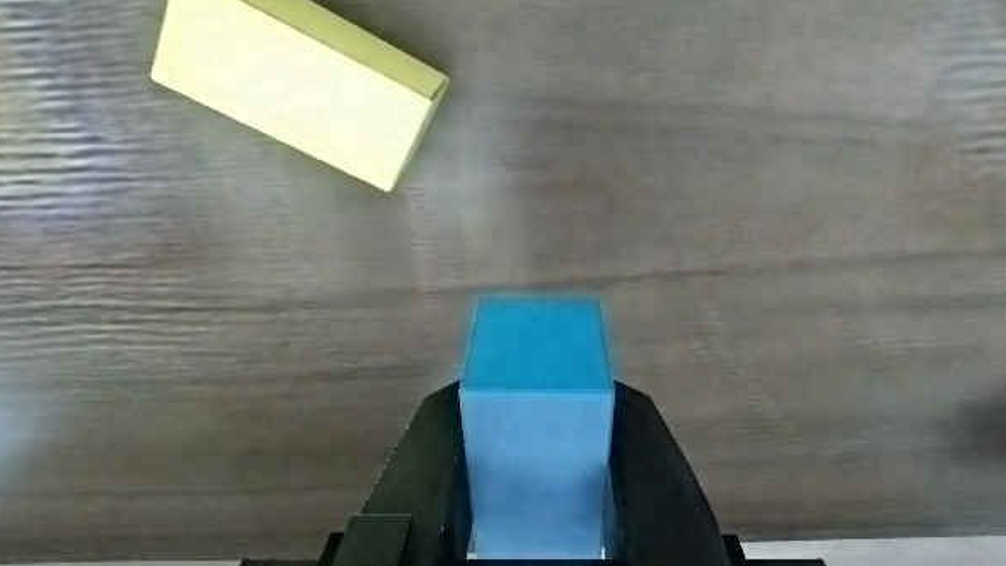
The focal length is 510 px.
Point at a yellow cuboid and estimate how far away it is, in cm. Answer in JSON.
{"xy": [327, 69], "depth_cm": 12.0}
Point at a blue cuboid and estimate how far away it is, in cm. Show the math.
Pixel: (550, 398)
Edges: (463, 428), (611, 428)
Size in the image = 611 − 463 = 148 px
Physical size ≈ 2.8 cm
Distance = focal length × physical size / size in the image = 510 × 2.8 / 148 = 9.6 cm
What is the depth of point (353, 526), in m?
0.084
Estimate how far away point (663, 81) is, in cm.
15.1
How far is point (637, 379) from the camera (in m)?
0.203
